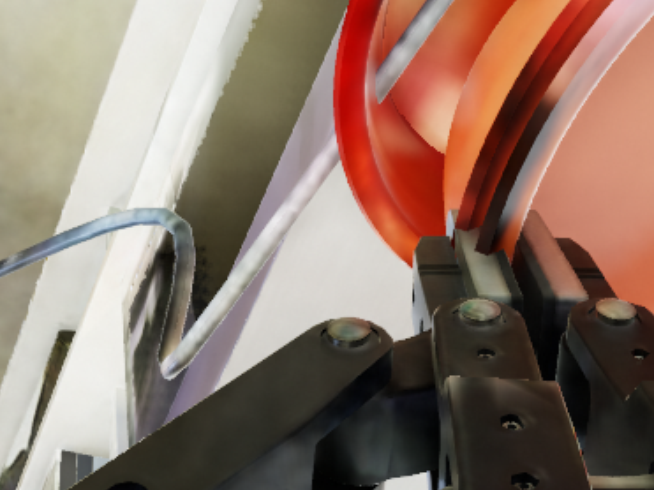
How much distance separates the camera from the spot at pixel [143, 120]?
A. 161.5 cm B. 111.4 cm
B. 111.4 cm
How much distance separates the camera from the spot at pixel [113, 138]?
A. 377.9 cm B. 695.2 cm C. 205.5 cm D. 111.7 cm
D. 111.7 cm
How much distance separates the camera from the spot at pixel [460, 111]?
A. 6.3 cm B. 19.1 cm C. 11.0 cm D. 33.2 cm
B. 19.1 cm
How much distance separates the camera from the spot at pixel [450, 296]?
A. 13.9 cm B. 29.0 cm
A. 13.9 cm
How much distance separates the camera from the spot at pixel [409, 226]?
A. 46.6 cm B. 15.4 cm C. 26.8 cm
C. 26.8 cm
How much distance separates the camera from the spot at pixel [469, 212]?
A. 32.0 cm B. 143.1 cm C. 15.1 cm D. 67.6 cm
C. 15.1 cm
